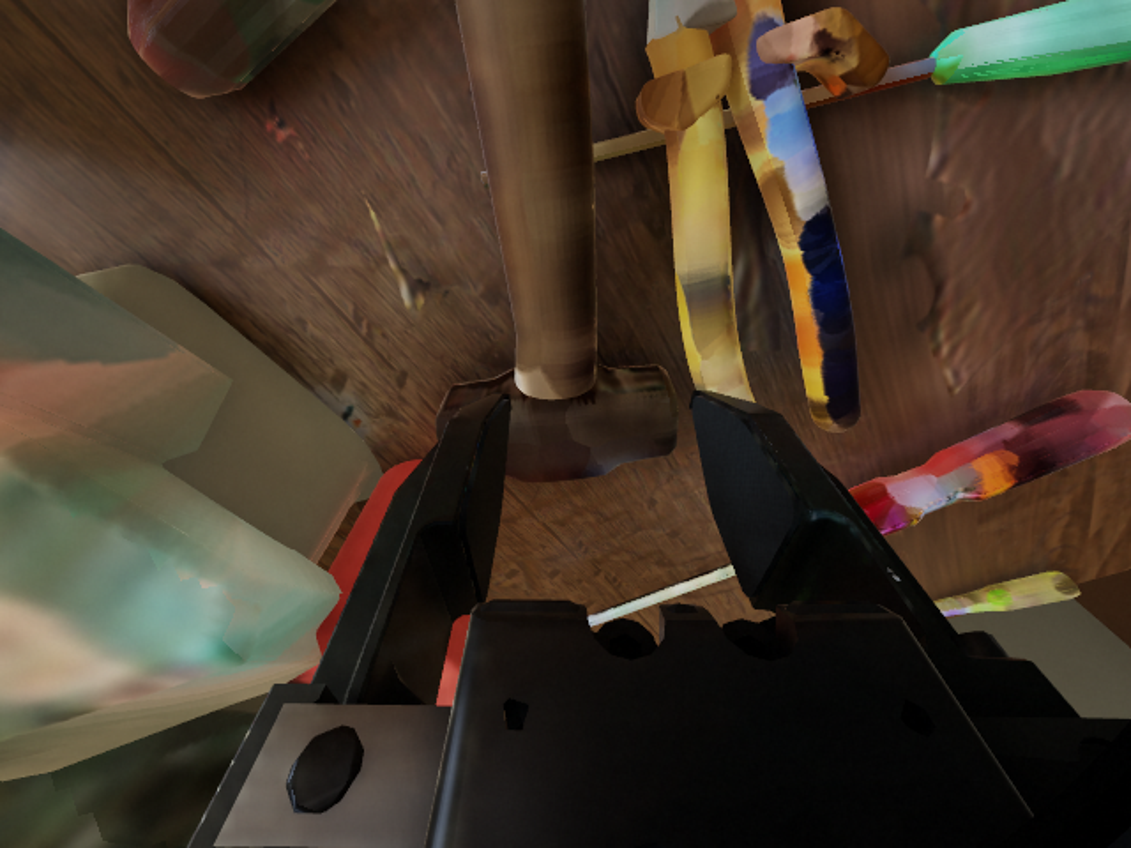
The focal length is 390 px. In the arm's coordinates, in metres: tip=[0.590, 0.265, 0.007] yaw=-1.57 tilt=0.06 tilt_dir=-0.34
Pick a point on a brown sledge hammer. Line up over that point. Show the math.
Brown sledge hammer: at (612, 414)
Where the gripper would land: (592, 330)
Offset right in the picture ≈ 0.005 m
Offset up in the picture ≈ -0.016 m
Picture right, in the arm's axes = (cos(yaw), sin(yaw)) = (cos(-1.57), sin(-1.57)) = (0.001, -1.000)
Picture up, in the arm's axes = (-sin(yaw), cos(yaw)) = (1.000, 0.001)
Move = offset right × picture right + offset up × picture up = 0.005 × (0.001, -1.000) + (-0.016) × (1.000, 0.001) = (-0.016, -0.005) m
New position = tip + move = (0.590, 0.265) + (-0.016, -0.005) = (0.574, 0.260) m
Distance to move = √((-0.016)² + (-0.005)²) = 0.017 m
Lined up already (within 0.02 m)? 0.017 < 0.02, so yes
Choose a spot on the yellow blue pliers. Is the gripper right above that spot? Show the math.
Yellow blue pliers: at (744, 62)
Where the gripper would land: (592, 330)
Offset right in the picture ≈ 0.034 m
Offset up in the picture ≈ 0.075 m
Picture right, in the arm's axes = (cos(yaw), sin(yaw)) = (cos(-1.57), sin(-1.57)) = (0.001, -1.000)
Picture up, in the arm's axes = (-sin(yaw), cos(yaw)) = (1.000, 0.001)
Move = offset right × picture right + offset up × picture up = 0.034 × (0.001, -1.000) + 0.075 × (1.000, 0.001) = (0.075, -0.034) m
New position = tip + move = (0.590, 0.265) + (0.075, -0.034) = (0.665, 0.231) m
Distance to move = √(0.075² + (-0.034)²) = 0.082 m
Lined up (within 0.02 m)? 0.082 ≥ 0.02, so no
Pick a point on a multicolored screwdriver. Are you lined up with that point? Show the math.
Multicolored screwdriver: at (951, 469)
Where the gripper would land: (592, 330)
Offset right in the picture ≈ 0.155 m
Offset up in the picture ≈ -0.057 m
Picture right, in the arm's axes = (cos(yaw), sin(yaw)) = (cos(-1.57), sin(-1.57)) = (0.001, -1.000)
Picture up, in the arm's axes = (-sin(yaw), cos(yaw)) = (1.000, 0.001)
Move = offset right × picture right + offset up × picture up = 0.155 × (0.001, -1.000) + (-0.057) × (1.000, 0.001) = (-0.057, -0.155) m
New position = tip + move = (0.590, 0.265) + (-0.057, -0.155) = (0.533, 0.110) m
Distance to move = √((-0.057)² + (-0.155)²) = 0.165 m
Lined up (within 0.02 m)? 0.165 ≥ 0.02, so no
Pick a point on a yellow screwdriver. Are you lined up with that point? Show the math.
Yellow screwdriver: at (1027, 596)
Where the gripper would land: (592, 330)
Offset right in the picture ≈ 0.264 m
Offset up in the picture ≈ -0.164 m
Picture right, in the arm's axes = (cos(yaw), sin(yaw)) = (cos(-1.57), sin(-1.57)) = (0.001, -1.000)
Picture up, in the arm's axes = (-sin(yaw), cos(yaw)) = (1.000, 0.001)
Move = offset right × picture right + offset up × picture up = 0.264 × (0.001, -1.000) + (-0.164) × (1.000, 0.001) = (-0.164, -0.264) m
New position = tip + move = (0.590, 0.265) + (-0.164, -0.264) = (0.426, 0.001) m
Distance to move = √((-0.164)² + (-0.264)²) = 0.311 m
Lined up (within 0.02 m)? 0.311 ≥ 0.02, so no
